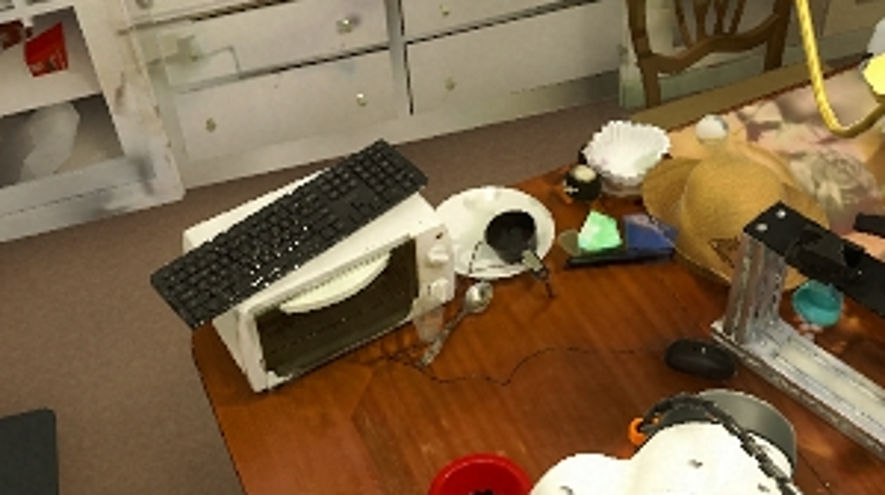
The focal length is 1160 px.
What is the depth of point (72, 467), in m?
2.769
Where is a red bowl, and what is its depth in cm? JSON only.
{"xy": [449, 493], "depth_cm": 168.3}
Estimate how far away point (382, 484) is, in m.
1.734
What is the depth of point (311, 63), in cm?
308.6
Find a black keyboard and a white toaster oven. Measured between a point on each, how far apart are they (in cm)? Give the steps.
Black keyboard: at (290, 243), depth ≈ 176.8 cm
White toaster oven: at (258, 337), depth ≈ 177.7 cm
Gap across the image ≈ 15.2 cm
Depth gap = 177.7 - 176.8 = 0.9 cm
Distance = √(gap across the image² + depth gap²) = √(15.2² + 0.9²) = 15.2 cm
